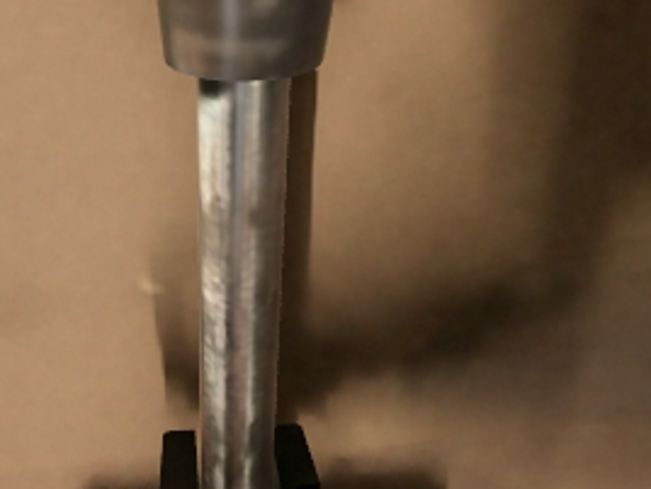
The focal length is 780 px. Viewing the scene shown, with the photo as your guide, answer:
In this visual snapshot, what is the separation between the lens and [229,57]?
108 millimetres

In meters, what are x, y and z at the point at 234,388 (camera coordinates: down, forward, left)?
(0.027, 0.148, 0.017)

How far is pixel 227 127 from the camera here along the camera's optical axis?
11.9cm

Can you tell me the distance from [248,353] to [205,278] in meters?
0.017

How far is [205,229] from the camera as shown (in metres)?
0.132

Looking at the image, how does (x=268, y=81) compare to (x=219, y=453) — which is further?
(x=219, y=453)

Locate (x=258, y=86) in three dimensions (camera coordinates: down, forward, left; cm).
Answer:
(-2.4, 11.6, 1.0)

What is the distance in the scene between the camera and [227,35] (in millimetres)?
106

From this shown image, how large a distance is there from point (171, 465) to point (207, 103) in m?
0.084

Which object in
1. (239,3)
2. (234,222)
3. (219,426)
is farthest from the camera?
(219,426)

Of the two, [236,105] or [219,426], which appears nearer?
[236,105]

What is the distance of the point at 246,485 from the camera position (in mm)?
162

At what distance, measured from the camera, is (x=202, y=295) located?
0.140 metres

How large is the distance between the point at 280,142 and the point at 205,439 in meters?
0.068

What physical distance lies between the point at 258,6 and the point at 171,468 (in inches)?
4.03

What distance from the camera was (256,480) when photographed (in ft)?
0.534

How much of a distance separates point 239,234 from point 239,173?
1.1 cm

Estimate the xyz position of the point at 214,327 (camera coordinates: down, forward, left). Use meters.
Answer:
(0.015, 0.141, 0.020)

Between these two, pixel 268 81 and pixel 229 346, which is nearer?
pixel 268 81

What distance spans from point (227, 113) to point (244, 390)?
0.056m

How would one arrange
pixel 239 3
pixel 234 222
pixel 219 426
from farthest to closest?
pixel 219 426
pixel 234 222
pixel 239 3

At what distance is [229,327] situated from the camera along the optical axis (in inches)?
5.52

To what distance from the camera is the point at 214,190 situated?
0.126 m
